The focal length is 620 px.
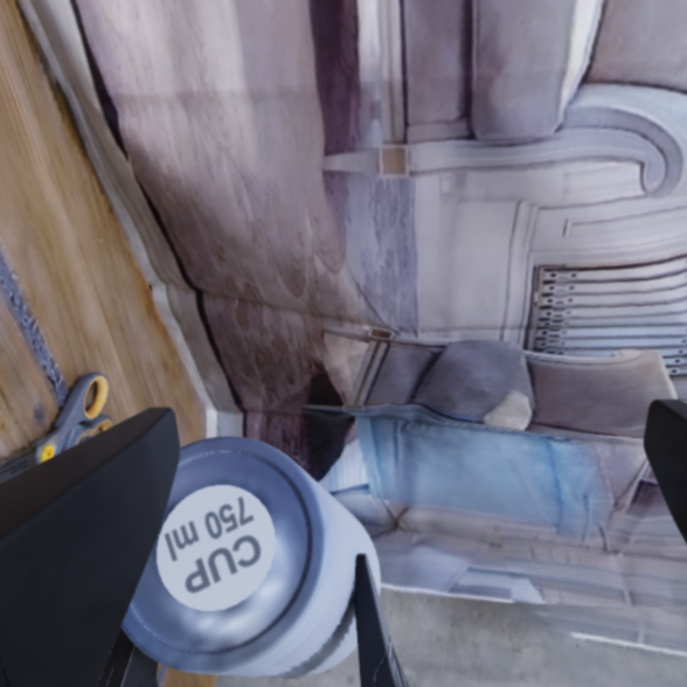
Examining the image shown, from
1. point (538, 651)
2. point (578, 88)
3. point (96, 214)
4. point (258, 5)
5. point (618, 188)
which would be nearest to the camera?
point (258, 5)

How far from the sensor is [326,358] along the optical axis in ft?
2.26

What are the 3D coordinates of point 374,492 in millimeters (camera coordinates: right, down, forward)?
(48, 226, 950)

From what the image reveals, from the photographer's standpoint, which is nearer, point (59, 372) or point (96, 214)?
point (59, 372)

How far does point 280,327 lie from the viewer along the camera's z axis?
2.200 ft

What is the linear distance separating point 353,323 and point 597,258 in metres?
0.24

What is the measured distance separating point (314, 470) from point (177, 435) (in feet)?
2.65

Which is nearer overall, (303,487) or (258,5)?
(303,487)

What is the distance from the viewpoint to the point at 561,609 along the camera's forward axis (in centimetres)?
102.9

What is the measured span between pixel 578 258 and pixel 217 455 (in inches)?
17.41

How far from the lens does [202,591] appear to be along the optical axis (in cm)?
19.5

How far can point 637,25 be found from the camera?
0.48m

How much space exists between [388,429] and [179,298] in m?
0.34

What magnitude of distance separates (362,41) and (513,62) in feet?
0.38

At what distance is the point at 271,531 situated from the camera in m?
0.20

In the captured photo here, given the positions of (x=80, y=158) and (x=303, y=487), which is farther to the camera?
(x=80, y=158)

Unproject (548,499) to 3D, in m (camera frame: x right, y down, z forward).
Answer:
(0.295, 0.224, 0.891)

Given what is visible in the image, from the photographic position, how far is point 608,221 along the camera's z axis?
536 mm

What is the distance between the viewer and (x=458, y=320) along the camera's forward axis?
598 mm

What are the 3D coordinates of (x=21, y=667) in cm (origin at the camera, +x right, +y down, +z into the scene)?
(-3.6, 3.7, 7.2)

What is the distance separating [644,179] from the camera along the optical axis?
1.759ft

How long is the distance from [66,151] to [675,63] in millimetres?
513

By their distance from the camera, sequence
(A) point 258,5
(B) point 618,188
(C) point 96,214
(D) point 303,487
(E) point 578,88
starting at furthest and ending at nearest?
(C) point 96,214 → (B) point 618,188 → (E) point 578,88 → (A) point 258,5 → (D) point 303,487
